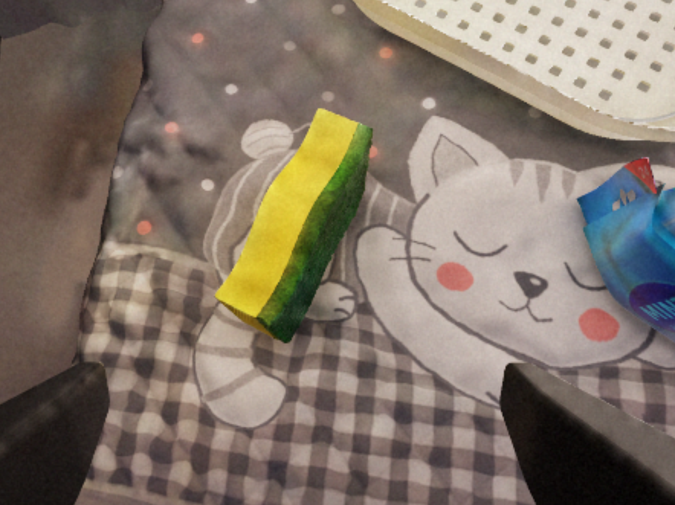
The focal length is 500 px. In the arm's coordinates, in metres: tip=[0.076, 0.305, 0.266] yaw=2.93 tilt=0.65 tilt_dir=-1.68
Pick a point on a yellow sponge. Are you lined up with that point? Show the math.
Yellow sponge: at (286, 220)
Spot straight below the gripper: (329, 397)
Gap right in the image ~ -0.016 m
Gap up in the image ~ 0.073 m
Image right, in the arm's axes = (cos(yaw), sin(yaw)) = (cos(2.93), sin(2.93)) = (-0.978, 0.210)
Image up, in the arm's axes = (-sin(yaw), cos(yaw)) = (-0.210, -0.978)
Move = gap right * image right + gap up * image up = -0.016 * (-0.978, 0.210) + 0.073 * (-0.210, -0.978) = (0.000, -0.075) m
Target = tip + move = (0.076, 0.305) + (0.000, -0.075) = (0.076, 0.230) m
Distance to move = sqrt(0.000**2 + (-0.075)**2) = 0.075 m
Lined up (within 0.02 m)? 0.075 >= 0.02, so no
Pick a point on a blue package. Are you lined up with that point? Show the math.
Blue package: at (655, 254)
Spot straight below the gripper: (329, 397)
Gap right in the image ~ 0.141 m
Gap up in the image ~ 0.058 m
Image right, in the arm's axes = (cos(yaw), sin(yaw)) = (cos(2.93), sin(2.93)) = (-0.978, 0.210)
Image up, in the arm's axes = (-sin(yaw), cos(yaw)) = (-0.210, -0.978)
Move = gap right * image right + gap up * image up = 0.141 * (-0.978, 0.210) + 0.058 * (-0.210, -0.978) = (-0.150, -0.027) m
Target = tip + move = (0.076, 0.305) + (-0.150, -0.027) = (-0.074, 0.278) m
Distance to move = sqrt((-0.150)**2 + (-0.027)**2) = 0.152 m
Lined up (within 0.02 m)? 0.152 >= 0.02, so no
